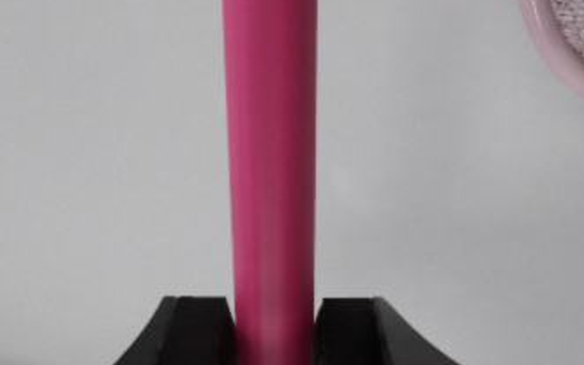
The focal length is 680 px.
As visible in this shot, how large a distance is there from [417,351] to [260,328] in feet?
0.10

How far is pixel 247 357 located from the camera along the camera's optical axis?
4.99 inches

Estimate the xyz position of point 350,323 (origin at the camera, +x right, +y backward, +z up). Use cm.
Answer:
(1.0, -12.4, -2.5)

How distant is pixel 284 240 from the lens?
11.4cm

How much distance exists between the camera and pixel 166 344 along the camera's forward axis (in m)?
0.12

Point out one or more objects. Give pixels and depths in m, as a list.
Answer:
- pink marker pen (281,22): 0.098 m

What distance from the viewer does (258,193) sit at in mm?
110

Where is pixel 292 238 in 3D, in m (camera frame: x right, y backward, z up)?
(0.000, -0.114, -0.009)

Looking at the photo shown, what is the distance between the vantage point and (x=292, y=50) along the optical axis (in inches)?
3.95

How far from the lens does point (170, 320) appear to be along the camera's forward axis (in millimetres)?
127

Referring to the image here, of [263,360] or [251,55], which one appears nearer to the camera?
[251,55]

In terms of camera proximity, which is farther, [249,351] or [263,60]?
[249,351]

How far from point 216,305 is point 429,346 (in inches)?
1.75

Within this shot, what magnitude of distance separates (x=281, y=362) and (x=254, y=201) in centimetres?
3.3

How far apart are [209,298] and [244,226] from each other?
0.03 m

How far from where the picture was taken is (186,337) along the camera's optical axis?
0.394 ft

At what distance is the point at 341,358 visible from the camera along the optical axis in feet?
0.37

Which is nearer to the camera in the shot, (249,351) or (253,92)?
(253,92)
